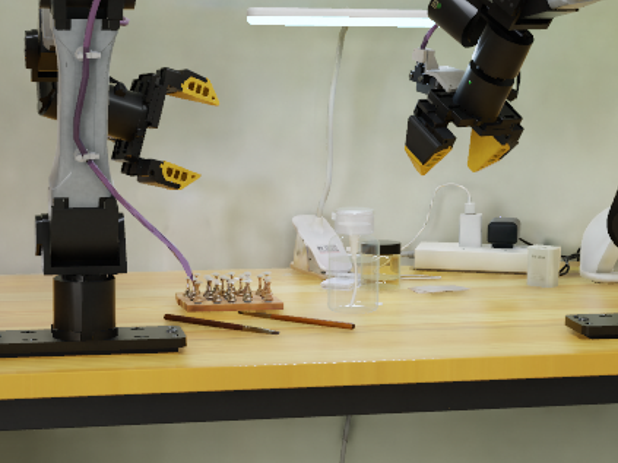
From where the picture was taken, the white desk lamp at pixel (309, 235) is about 8 ft away.
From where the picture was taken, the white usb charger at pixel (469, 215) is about 8 ft away.
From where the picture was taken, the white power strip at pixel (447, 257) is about 8 ft away.
